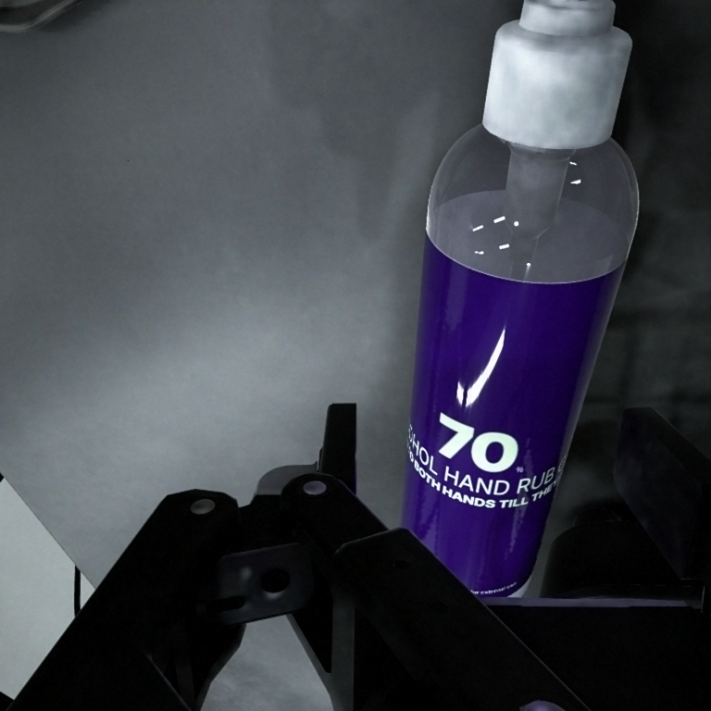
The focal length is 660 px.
Say the move that gets the fingers lined up with the spot at (71, 125). Give it in meters.
0.113 metres to the left and 0.072 metres up
Say the move that gets the fingers lined up with the spot at (604, 513). Give it in meters.
0.057 metres to the right and 0.060 metres down
Say the move that gets the fingers lined up with the spot at (270, 44). Give it in meters.
0.053 metres to the left and 0.091 metres up
